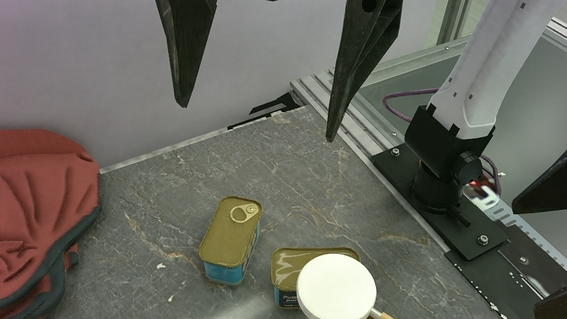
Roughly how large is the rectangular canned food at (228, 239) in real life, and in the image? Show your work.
True size ≈ 10.6 cm
Edge pixels: (214, 281), (244, 197)
Size in the image = √((244 - 214)² + (281 - 197)²) = 89 px
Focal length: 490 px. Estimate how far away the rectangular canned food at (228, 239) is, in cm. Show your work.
Distance = focal length × true size / size in the image = 490 × 10.6 / 89 = 58.4 cm
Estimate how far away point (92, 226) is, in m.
0.63
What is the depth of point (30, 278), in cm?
54.2
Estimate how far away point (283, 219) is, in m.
0.65
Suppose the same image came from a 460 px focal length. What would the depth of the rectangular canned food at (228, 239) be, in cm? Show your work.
Distance = focal length × true size / size in the image = 460 × 10.6 / 89 = 54.8 cm
